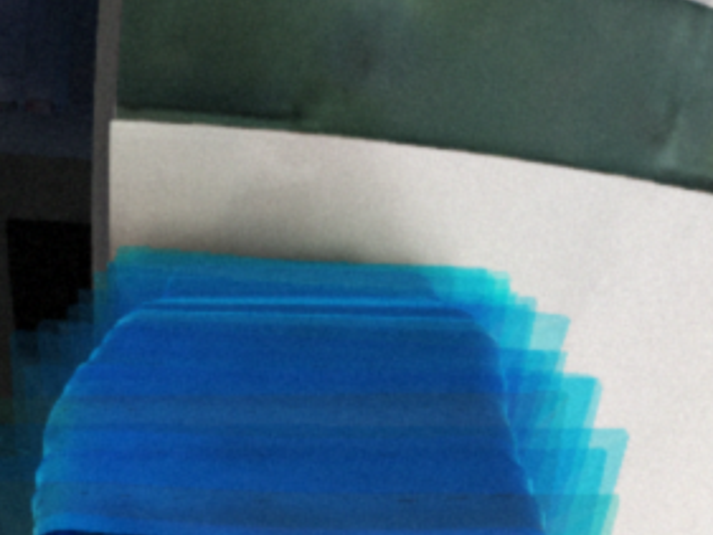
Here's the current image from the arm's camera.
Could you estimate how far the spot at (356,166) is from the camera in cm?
25.4 cm
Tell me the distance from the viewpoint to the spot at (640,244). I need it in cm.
27.2 cm
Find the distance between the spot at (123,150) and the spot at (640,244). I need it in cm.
20.4 cm
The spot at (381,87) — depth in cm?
24.7 cm
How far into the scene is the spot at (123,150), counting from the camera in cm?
24.5 cm
